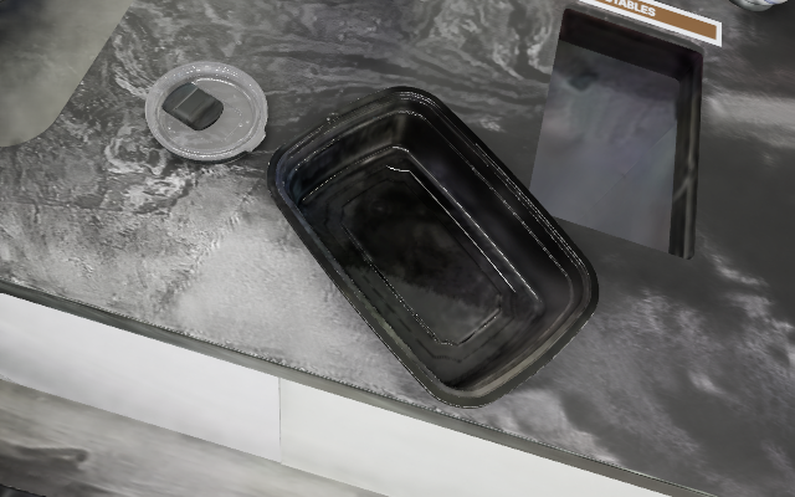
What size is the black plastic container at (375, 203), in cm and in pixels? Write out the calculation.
Actual span ≈ 22.8 cm
Edge pixels: (326, 115), (542, 367)
Apparent span = √((542 − 326)² + (367 − 115)²) = 332 px
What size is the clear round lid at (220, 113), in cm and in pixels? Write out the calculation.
Actual span ≈ 8.7 cm
Edge pixels: (145, 113), (267, 113)
Apparent span = 267 − 145 = 122 px
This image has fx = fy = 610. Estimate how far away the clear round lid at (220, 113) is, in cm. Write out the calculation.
Distance from the camera = focal length × actual span ÷ apparent span = 610 × 8.7 ÷ 122 = 43.5 cm
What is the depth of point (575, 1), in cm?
60.7
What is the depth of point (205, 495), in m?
1.154
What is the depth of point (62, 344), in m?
0.613
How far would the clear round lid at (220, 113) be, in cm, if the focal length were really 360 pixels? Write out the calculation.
Distance from the camera = focal length × actual span ÷ apparent span = 360 × 8.7 ÷ 122 = 25.7 cm
